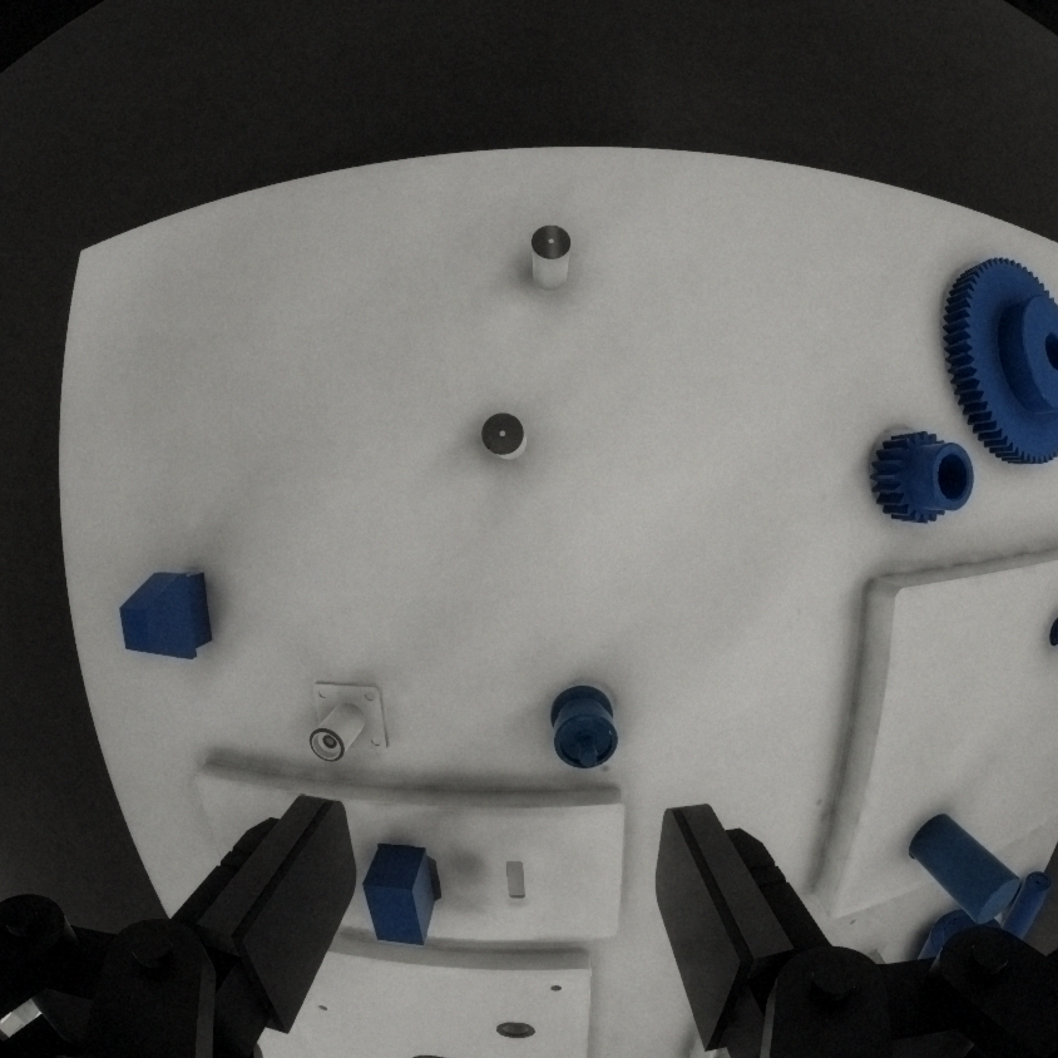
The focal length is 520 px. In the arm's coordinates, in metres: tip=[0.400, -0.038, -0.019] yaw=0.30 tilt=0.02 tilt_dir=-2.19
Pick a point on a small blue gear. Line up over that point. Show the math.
Small blue gear: pixel (930, 484)
Going straight down, the gripper lands at: (514, 745)
Error right in the image ≈ 0.093 m
Error up in the image ≈ 0.062 m
Image right, in the arm's axes = (cos(yaw), sin(yaw)) = (cos(0.30), sin(0.30)) = (0.955, 0.296)
Image up, in the arm's axes = (-sin(yaw), cos(yaw)) = (-0.296, 0.955)
Move = error right × image right + error up × image up = 0.093 × (0.955, 0.296) + 0.062 × (-0.296, 0.955) = (0.070, 0.087) m
Goal = tip + move = (0.400, -0.038) + (0.070, 0.087) = (0.470, 0.049) m
Distance to move = √(0.070² + 0.087²) = 0.112 m
Lined up before moving (within 0.02 m)? 0.112 ≥ 0.02, so no
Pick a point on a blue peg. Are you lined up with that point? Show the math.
Blue peg: pixel (957, 850)
Going straight down, the gripper lands at: (514, 745)
Error right in the image ≈ 0.119 m
Error up in the image ≈ -0.036 m
Image right, in the arm's axes = (cos(yaw), sin(yaw)) = (cos(0.30), sin(0.30)) = (0.955, 0.296)
Image up, in the arm's axes = (-sin(yaw), cos(yaw)) = (-0.296, 0.955)
Move = error right × image right + error up × image up = 0.119 × (0.955, 0.296) + (-0.036) × (-0.296, 0.955) = (0.124, 0.001) m
Goal = tip + move = (0.400, -0.038) + (0.124, 0.001) = (0.524, -0.037) m
Distance to move = √(0.124² + 0.001²) = 0.124 m
Lined up (within 0.02 m)? 0.124 ≥ 0.02, so no
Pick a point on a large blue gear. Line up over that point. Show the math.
Large blue gear: pixel (1000, 316)
Going straight down, the gripper lands at: (514, 745)
Error right in the image ≈ 0.138 m
Error up in the image ≈ 0.110 m
Image right, in the arm's axes = (cos(yaw), sin(yaw)) = (cos(0.30), sin(0.30)) = (0.955, 0.296)
Image up, in the arm's axes = (-sin(yaw), cos(yaw)) = (-0.296, 0.955)
Move = error right × image right + error up × image up = 0.138 × (0.955, 0.296) + 0.110 × (-0.296, 0.955) = (0.099, 0.146) m
Goal = tip + move = (0.400, -0.038) + (0.099, 0.146) = (0.499, 0.108) m
Distance to move = √(0.099² + 0.146²) = 0.176 m
Lined up before moving (within 0.02 m)? 0.176 ≥ 0.02, so no
